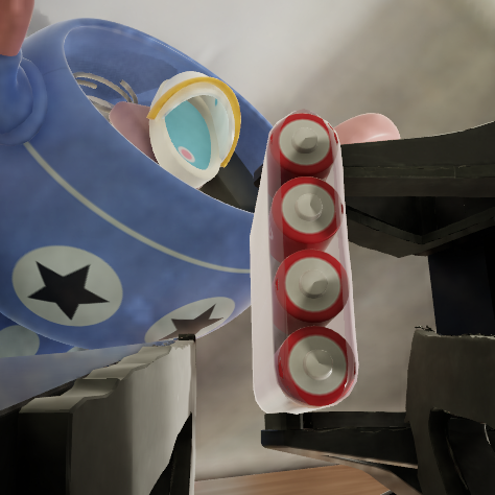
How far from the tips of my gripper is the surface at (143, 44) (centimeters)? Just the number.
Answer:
22.4
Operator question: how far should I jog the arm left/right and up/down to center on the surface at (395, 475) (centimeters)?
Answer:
2.3 to the right; 3.3 down
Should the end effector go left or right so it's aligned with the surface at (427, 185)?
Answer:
right
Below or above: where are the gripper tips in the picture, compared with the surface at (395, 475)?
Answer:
above
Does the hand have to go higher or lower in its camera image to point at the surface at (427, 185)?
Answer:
up
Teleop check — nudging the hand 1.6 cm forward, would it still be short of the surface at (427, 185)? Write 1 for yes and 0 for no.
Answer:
1
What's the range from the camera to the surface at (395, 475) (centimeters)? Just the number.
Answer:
11.9
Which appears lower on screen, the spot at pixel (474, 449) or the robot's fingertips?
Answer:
the spot at pixel (474, 449)
